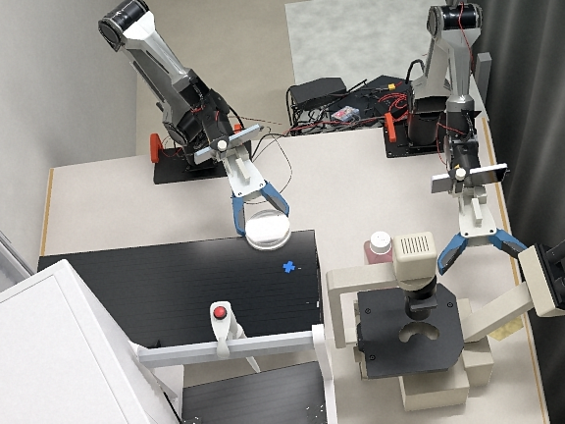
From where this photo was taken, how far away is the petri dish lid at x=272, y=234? 4.5 feet
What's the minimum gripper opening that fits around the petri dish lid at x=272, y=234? 0.3 feet
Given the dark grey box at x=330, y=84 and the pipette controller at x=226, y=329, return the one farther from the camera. the dark grey box
